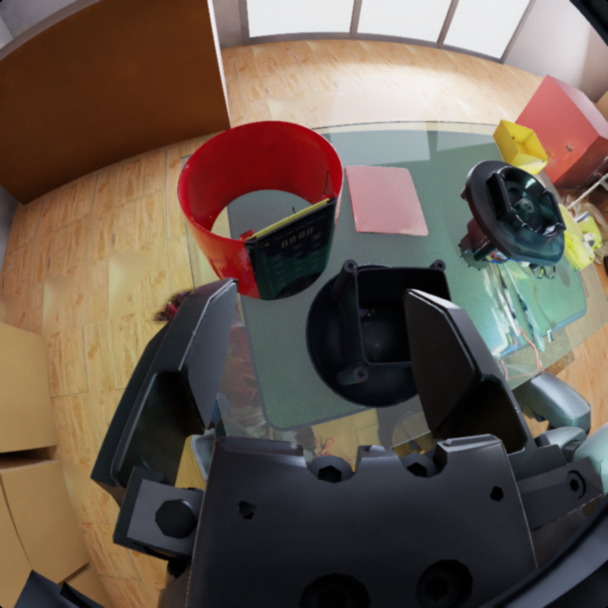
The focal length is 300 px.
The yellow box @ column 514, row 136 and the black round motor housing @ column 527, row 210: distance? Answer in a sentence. It's about 456 mm.
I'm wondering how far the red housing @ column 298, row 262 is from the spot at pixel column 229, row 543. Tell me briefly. Just about 343 mm.
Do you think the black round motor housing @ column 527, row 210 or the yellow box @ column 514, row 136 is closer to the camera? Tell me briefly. The black round motor housing, I think.
